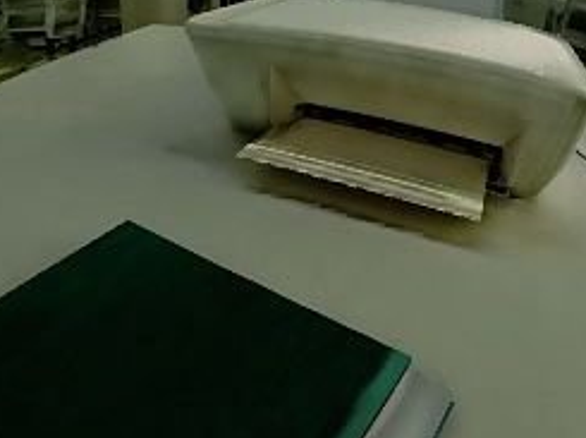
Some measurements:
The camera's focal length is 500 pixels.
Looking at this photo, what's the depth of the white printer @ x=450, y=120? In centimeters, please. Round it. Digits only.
49

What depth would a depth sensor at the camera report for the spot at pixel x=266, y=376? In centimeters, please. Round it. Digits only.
28

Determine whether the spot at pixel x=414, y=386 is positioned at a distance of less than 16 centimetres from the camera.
No.

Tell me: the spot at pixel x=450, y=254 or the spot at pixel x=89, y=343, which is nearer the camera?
spot at pixel x=89, y=343

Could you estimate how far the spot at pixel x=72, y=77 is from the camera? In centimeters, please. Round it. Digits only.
80

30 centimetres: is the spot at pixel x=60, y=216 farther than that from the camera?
Yes.

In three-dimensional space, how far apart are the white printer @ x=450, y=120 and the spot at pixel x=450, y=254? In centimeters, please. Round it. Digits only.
15

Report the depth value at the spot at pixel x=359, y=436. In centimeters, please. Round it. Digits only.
25

